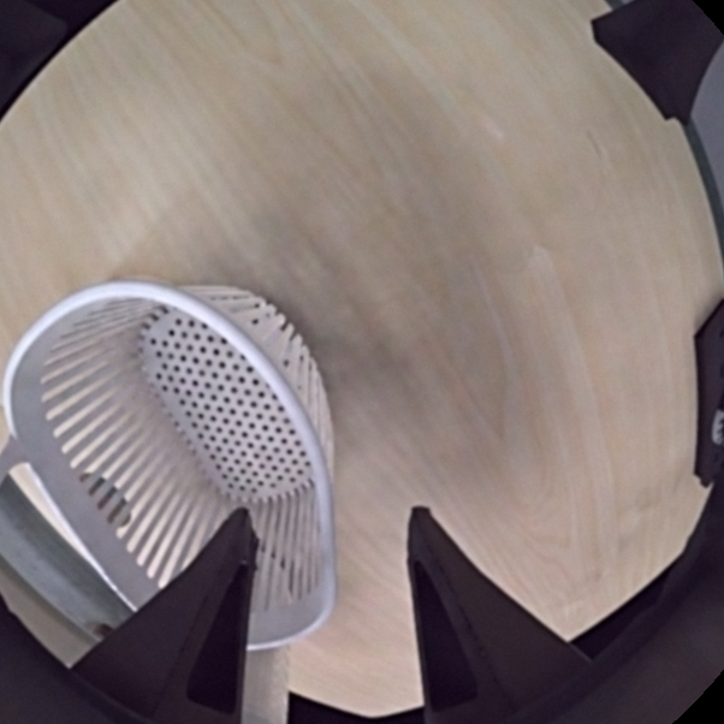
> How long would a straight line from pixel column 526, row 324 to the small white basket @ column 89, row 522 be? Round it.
22 cm
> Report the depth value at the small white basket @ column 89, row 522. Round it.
9 cm
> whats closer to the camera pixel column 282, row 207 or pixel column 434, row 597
pixel column 434, row 597
